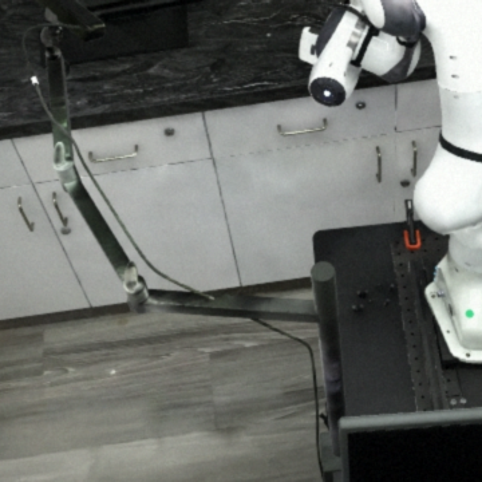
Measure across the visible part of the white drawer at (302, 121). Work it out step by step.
Physical span ≈ 40.9 cm
Edges: (208, 135), (394, 108)
Span in the image = √((394 − 208)² + (135 − 108)²) = 188 px
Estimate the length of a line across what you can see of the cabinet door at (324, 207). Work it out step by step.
Physical span ≈ 41.5 cm
Edges: (227, 222), (394, 197)
Span in the image = √((394 − 227)² + (222 − 197)²) = 169 px
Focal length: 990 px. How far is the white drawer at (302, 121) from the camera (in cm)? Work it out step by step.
Distance = focal length × physical span / span in the image = 990 × 40.9 / 188 = 215.4 cm
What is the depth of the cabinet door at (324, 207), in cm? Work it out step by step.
Distance = focal length × physical span / span in the image = 990 × 41.5 / 169 = 243.1 cm
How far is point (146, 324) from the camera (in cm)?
275.8
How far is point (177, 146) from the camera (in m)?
2.177
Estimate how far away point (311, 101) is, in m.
2.105
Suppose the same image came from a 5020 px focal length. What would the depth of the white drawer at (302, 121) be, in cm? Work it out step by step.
Distance = focal length × physical span / span in the image = 5020 × 40.9 / 188 = 1092.1 cm
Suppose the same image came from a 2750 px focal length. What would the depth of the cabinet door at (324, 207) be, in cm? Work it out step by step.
Distance = focal length × physical span / span in the image = 2750 × 41.5 / 169 = 675.3 cm
